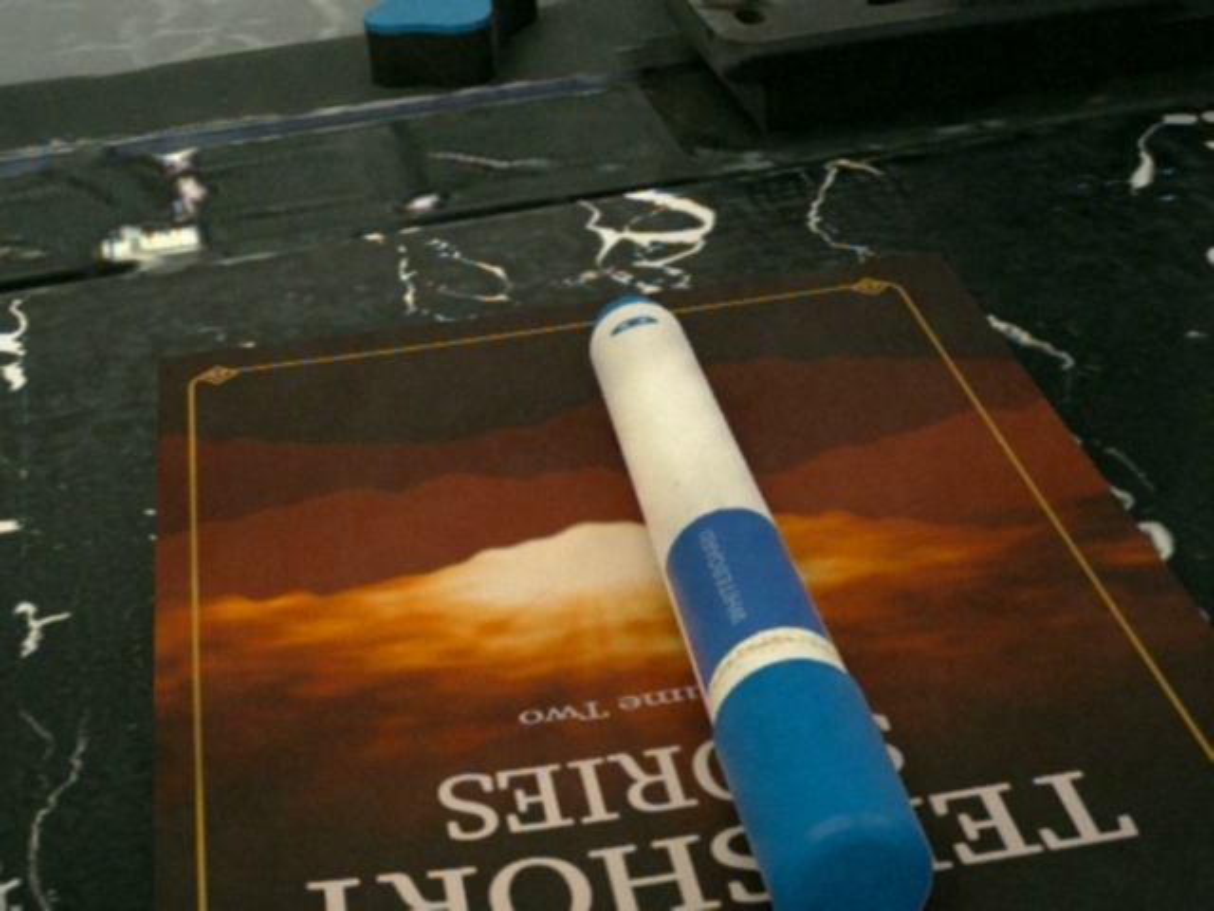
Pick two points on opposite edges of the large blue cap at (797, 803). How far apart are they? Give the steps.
Physical size ≈ 1.8 cm
Edges: (741, 825), (895, 767)
Size in pixels = √((895 - 741)² + (825 - 767)²) = 165 px
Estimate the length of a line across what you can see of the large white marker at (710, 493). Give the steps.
Physical size ≈ 1.6 cm
Edges: (645, 519), (752, 478)
Size in pixels = √((752 - 645)² + (519 - 478)²) = 115 px
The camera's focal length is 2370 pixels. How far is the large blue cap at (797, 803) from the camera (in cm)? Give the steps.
Depth = focal length · physical size / size in pixels = 2370 · 1.8 / 165 = 25.9 cm
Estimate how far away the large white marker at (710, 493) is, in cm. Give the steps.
Depth = focal length · physical size / size in pixels = 2370 · 1.6 / 115 = 33.0 cm
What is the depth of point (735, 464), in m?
0.323
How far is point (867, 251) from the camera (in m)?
0.475
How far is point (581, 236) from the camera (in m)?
0.493
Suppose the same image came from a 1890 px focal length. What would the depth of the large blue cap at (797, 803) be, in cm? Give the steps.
Depth = focal length · physical size / size in pixels = 1890 · 1.8 / 165 = 20.6 cm
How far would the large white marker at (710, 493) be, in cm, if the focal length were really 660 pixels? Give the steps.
Depth = focal length · physical size / size in pixels = 660 · 1.6 / 115 = 9.2 cm
